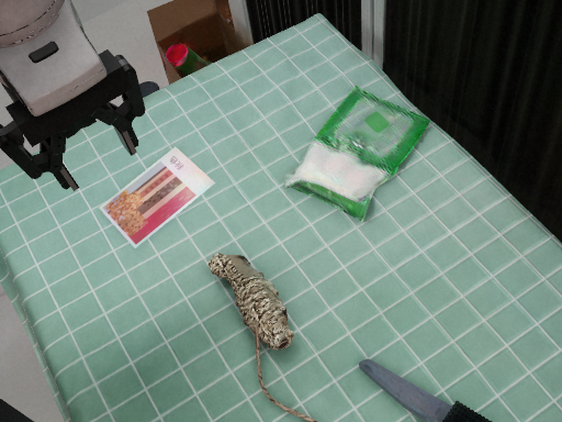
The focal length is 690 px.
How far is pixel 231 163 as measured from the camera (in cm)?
98.3

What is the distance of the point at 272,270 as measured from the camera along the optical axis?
88.5cm

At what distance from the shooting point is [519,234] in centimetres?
87.0

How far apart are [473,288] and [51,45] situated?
0.564 m

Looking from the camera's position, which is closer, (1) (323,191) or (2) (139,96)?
(2) (139,96)

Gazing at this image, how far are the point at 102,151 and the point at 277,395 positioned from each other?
1.499ft

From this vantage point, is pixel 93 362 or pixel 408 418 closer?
pixel 408 418

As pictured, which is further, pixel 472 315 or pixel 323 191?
pixel 323 191

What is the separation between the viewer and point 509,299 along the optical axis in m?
0.827

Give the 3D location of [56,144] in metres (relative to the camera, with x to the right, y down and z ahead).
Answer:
(-0.203, -0.060, 0.627)

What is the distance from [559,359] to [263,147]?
47.4 centimetres

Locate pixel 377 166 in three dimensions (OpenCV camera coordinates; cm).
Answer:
(13.0, -6.0, 94.0)

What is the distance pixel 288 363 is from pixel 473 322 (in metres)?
0.224

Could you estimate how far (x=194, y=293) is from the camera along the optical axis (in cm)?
88.0

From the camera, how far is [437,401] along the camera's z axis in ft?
2.504

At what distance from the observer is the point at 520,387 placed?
0.771 meters

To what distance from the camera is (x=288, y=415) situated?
2.573 feet
